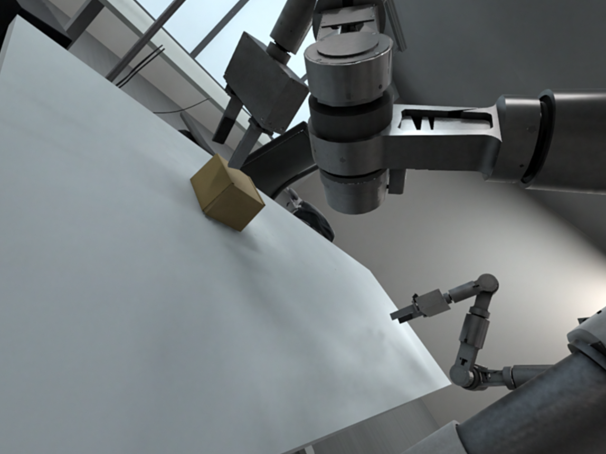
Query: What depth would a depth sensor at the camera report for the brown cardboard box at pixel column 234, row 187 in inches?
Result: 23 inches
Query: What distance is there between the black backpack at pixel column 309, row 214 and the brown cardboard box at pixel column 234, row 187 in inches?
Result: 59 inches
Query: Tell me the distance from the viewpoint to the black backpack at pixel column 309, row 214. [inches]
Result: 82 inches
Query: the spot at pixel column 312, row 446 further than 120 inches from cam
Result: no
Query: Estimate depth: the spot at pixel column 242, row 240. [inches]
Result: 26 inches
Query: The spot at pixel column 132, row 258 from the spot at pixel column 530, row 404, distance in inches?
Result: 25 inches
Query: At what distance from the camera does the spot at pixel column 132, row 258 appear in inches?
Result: 14 inches
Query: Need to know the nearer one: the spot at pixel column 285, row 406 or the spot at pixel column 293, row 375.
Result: the spot at pixel column 285, row 406
